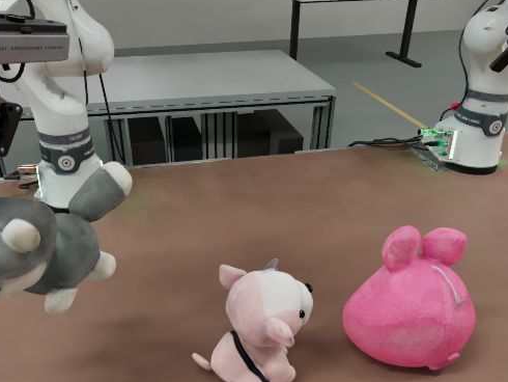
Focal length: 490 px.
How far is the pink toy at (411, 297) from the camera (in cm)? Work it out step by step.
Physical size: about 19.5 cm
Opposite edges: (403, 366), (419, 232)
Size in the image = sqrt((419 - 403)^2 + (366 - 232)^2) = 135 px
Distance = focal length * physical size / size in the image = 490 * 19.5 / 135 = 70.8 cm
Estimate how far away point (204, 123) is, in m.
2.14
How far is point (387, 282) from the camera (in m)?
0.71
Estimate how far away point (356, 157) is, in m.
1.41
